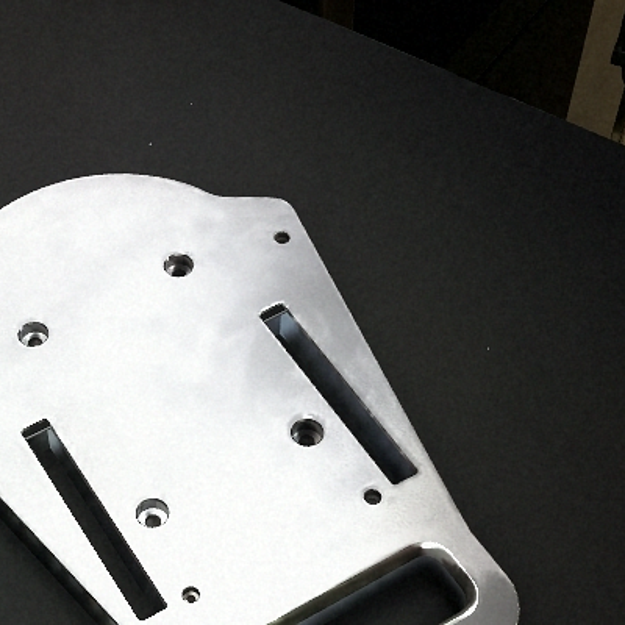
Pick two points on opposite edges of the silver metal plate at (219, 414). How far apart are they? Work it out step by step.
True size ≈ 16.1 cm
Edges: (29, 550), (371, 350)
Apparent size = sqrt((371 - 29)^2 + (550 - 350)^2) = 396 px
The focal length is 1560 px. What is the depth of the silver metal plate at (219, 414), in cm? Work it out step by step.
Distance = focal length * true size / apparent size = 1560 * 16.1 / 396 = 63.4 cm
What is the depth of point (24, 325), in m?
0.656
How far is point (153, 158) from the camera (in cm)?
73.9
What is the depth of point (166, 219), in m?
0.687
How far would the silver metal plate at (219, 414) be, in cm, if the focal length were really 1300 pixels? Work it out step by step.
Distance = focal length * true size / apparent size = 1300 * 16.1 / 396 = 52.9 cm
